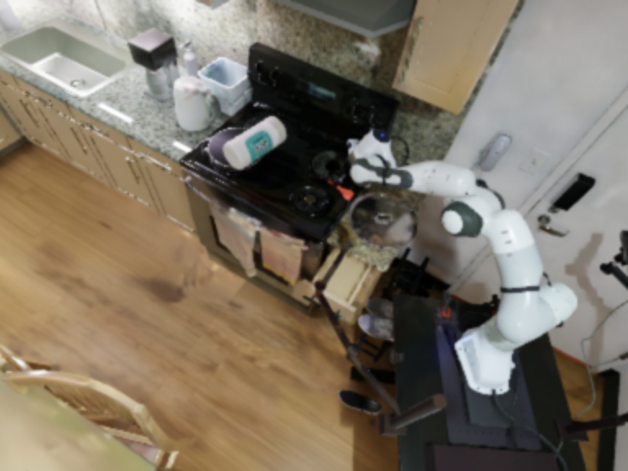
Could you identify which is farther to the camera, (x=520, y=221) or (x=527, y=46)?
(x=527, y=46)

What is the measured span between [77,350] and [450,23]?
2338mm

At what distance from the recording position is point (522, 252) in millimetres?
958

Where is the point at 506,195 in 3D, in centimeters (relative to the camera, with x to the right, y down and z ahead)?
(89.3, -18.6, 167.8)

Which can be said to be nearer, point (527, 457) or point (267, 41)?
point (527, 457)

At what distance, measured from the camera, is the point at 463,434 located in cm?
115.8

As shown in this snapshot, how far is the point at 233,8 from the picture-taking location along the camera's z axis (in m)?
1.707

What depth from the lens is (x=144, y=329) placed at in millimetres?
2146

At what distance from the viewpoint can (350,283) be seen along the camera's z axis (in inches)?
62.48

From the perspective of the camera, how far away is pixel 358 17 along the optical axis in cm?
101.1

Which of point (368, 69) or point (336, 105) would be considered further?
point (336, 105)

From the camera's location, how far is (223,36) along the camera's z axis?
185.3 centimetres

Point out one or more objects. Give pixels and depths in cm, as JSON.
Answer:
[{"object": "white kettle", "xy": [192, 89], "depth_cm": 170.7}, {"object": "striped dish towel", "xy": [239, 224], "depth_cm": 158.4}]

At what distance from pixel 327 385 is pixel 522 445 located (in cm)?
108.9

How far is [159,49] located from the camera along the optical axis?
1.770 meters

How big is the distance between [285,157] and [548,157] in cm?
111.8

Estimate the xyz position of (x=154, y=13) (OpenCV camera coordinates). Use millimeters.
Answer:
(-860, -1197, 1986)

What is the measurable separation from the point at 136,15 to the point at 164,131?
786 mm
